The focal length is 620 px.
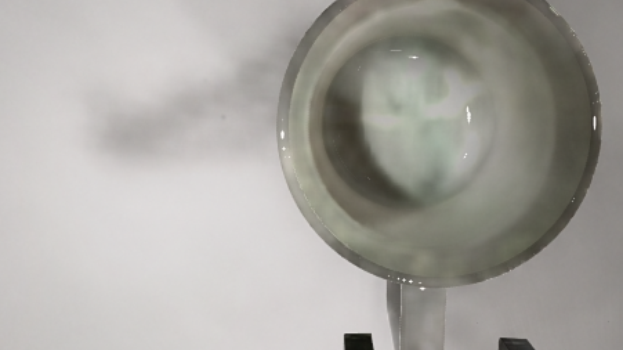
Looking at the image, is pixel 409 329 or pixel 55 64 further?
pixel 55 64

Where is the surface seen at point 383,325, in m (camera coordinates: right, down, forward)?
(0.032, 0.067, 0.275)

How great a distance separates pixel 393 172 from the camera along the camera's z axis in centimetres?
25.8

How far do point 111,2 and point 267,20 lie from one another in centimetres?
6.6

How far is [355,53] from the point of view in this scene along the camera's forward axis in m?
0.244

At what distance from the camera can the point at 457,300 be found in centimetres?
27.2

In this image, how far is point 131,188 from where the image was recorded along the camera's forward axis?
0.889 feet

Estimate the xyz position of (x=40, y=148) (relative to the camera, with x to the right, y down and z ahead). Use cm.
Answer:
(-11.6, -1.1, 27.0)

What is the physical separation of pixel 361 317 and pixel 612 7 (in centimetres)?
17.2

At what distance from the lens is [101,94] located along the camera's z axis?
26.7 centimetres

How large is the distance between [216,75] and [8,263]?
0.123 meters

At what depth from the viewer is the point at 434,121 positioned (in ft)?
0.837

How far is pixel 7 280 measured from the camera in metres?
0.277

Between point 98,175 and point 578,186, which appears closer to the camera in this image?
point 578,186

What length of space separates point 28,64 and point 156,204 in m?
0.080

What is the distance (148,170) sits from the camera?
27.0 cm

